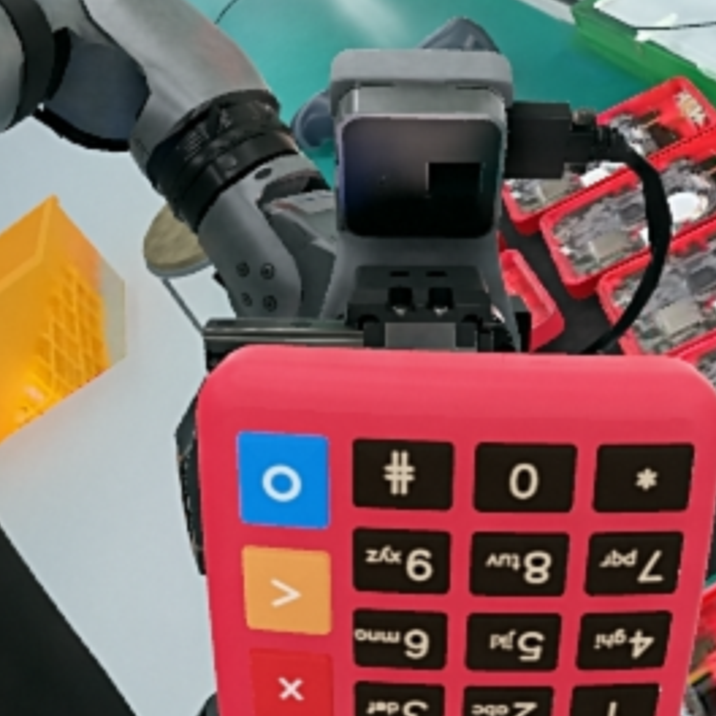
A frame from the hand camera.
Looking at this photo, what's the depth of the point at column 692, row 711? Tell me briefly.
Somewhere near 24.4 centimetres.

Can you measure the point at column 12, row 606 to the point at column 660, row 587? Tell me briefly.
Best guess: 19.1 centimetres.

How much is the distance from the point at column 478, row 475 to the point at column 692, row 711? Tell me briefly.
Somewhere around 20.1 centimetres.

